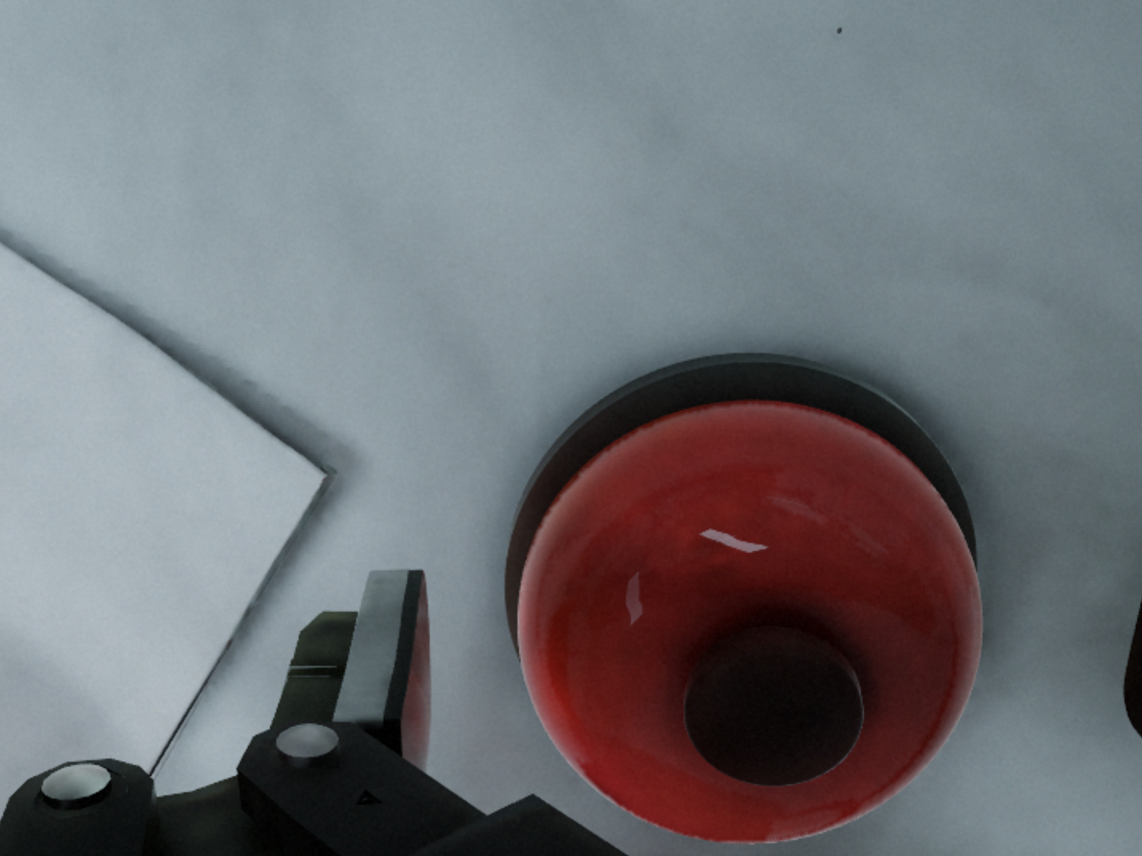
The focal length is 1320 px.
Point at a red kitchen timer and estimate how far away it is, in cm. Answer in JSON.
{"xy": [775, 550], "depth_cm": 16.5}
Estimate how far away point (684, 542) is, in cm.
16.7
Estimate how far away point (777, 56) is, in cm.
17.8
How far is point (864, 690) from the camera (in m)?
0.171
